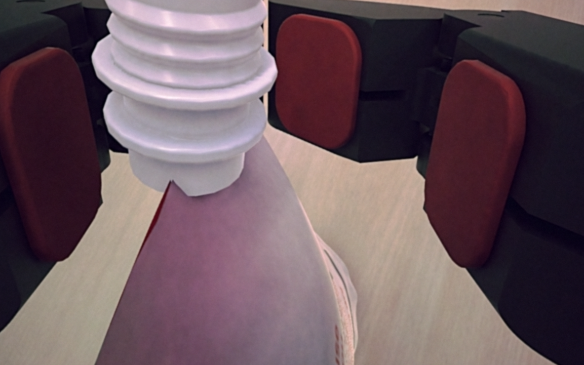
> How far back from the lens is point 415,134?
Around 123 millimeters.
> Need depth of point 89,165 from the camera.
Around 88 millimeters.
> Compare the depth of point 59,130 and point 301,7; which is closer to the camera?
Point 59,130.
